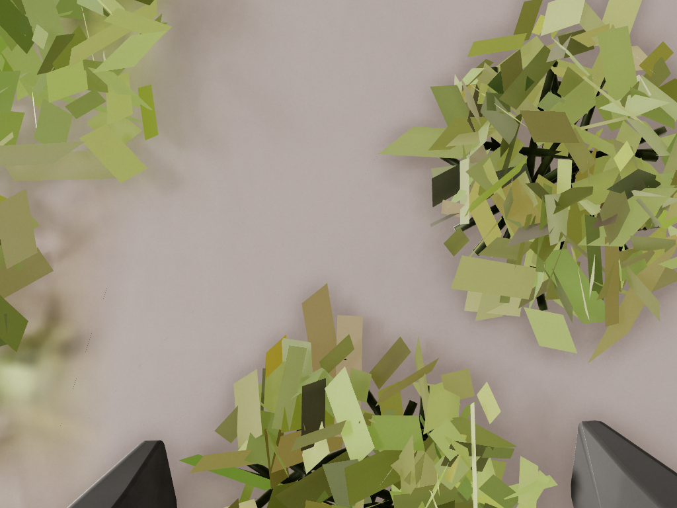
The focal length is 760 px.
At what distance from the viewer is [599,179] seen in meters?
0.109

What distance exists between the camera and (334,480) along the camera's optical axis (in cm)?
10.0

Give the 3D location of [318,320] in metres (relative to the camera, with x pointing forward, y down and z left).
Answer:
(0.112, 0.010, 0.003)

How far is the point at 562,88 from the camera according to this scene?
111 millimetres

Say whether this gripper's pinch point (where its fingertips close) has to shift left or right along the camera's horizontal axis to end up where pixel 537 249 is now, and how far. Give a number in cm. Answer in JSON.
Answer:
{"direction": "right", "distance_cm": 2.2}

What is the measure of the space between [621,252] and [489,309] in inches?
0.81

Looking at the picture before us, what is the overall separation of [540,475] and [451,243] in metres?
0.034

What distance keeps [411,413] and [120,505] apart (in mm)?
43

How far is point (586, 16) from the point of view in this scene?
11.6 cm

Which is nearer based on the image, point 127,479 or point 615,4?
point 127,479

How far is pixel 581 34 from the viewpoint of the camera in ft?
0.375

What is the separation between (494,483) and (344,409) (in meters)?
0.022

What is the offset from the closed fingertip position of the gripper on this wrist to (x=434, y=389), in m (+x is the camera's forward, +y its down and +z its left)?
(0.000, -0.011, -0.009)

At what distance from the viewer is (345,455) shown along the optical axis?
0.105m

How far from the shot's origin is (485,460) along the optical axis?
0.105 metres

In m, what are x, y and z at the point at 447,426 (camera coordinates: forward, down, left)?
(0.103, 0.023, -0.015)

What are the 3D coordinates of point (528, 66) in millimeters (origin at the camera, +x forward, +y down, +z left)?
(110, -27, -27)

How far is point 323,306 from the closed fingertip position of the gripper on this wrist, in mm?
24

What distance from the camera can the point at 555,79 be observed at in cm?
11.8

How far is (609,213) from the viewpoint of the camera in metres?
0.104

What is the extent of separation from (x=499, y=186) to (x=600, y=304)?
0.85 inches

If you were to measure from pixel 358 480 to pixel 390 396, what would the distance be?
1.2 cm
